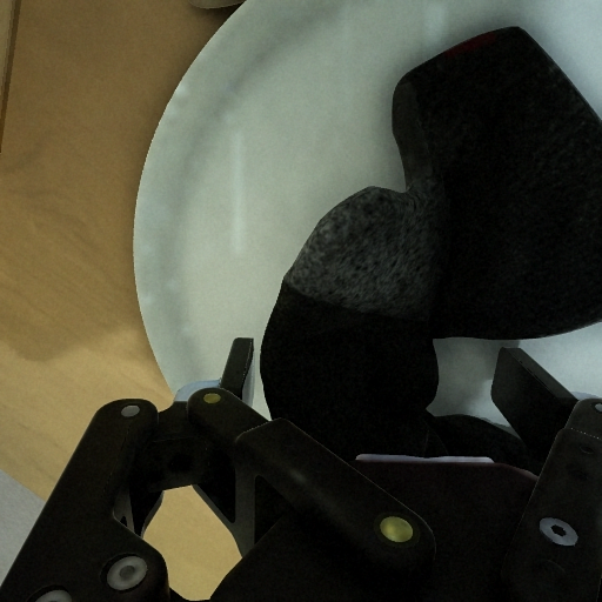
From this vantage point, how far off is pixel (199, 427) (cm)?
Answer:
Pixel (199, 427) sits about 10.5 centimeters away.
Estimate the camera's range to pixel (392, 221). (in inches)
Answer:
I'd say 4.3 inches.
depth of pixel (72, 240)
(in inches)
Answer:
Approximately 8.7 inches.
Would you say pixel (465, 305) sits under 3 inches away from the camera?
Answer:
No
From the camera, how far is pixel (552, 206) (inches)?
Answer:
5.1 inches.
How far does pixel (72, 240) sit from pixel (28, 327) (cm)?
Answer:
8.2 centimeters or so.
